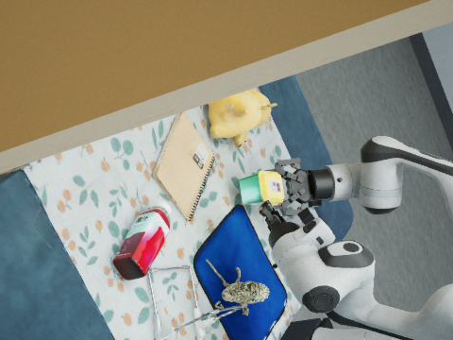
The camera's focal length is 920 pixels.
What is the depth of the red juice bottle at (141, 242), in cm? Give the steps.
True span ≈ 7.2 cm
Edges: (127, 234), (159, 252)
Apparent span = √((159 - 127)² + (252 - 234)²) = 37 px
Depth = focal length · true span / apparent span = 920 · 7.2 / 37 = 179.0 cm
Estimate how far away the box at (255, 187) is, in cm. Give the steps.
True span ≈ 10.2 cm
Edges: (239, 187), (282, 187)
Apparent span = 282 - 239 = 43 px
Depth = focal length · true span / apparent span = 920 · 10.2 / 43 = 218.2 cm
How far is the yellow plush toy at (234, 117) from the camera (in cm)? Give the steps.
True span ≈ 13.1 cm
Edges: (223, 137), (250, 90)
Apparent span = √((250 - 223)² + (137 - 90)²) = 54 px
Depth = focal length · true span / apparent span = 920 · 13.1 / 54 = 223.2 cm
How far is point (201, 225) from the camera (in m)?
2.068
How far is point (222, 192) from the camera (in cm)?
216.6
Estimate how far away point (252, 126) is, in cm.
217.8
